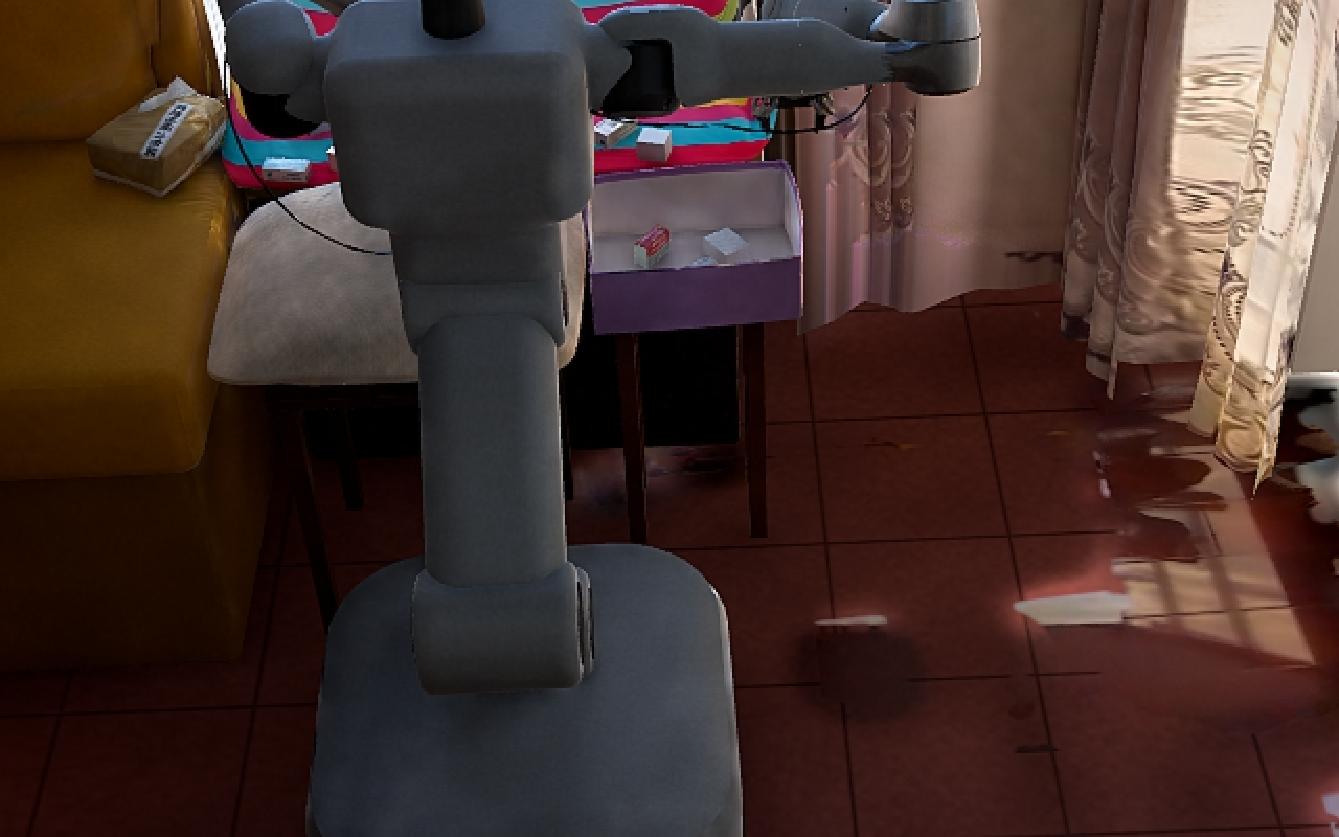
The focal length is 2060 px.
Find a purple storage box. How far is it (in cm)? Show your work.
Location: (626, 289)
Edge pixels: (588, 255), (803, 237)
Apparent size = √((803 − 588)² + (255 − 237)²) = 216 px
True size ≈ 33.2 cm
Distance from the camera = focal length × true size / apparent size = 2060 × 33.2 / 216 = 316.6 cm
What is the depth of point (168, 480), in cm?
295.1
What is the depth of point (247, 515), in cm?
330.9
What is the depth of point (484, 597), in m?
2.442
